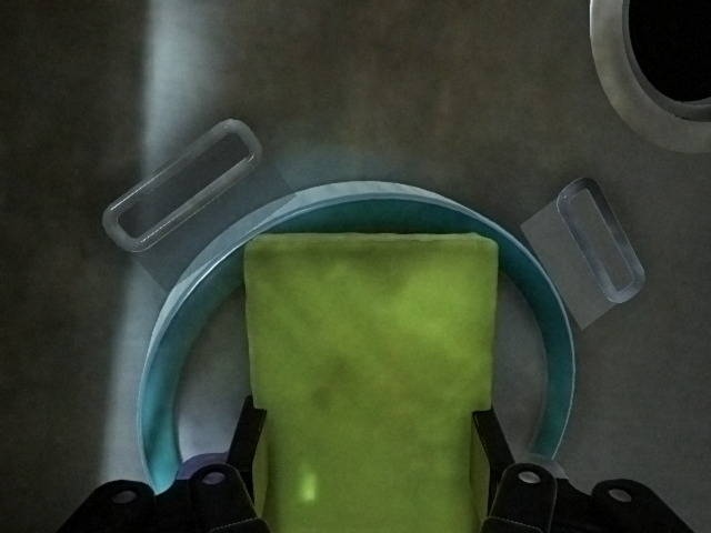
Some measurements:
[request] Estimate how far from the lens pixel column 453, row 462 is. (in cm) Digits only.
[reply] 17.5
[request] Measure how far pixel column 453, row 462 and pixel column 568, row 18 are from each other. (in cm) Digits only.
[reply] 15.1
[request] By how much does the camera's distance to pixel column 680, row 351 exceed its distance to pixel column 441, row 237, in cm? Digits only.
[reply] 8.9
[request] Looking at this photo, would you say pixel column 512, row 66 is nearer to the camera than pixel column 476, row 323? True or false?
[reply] False.
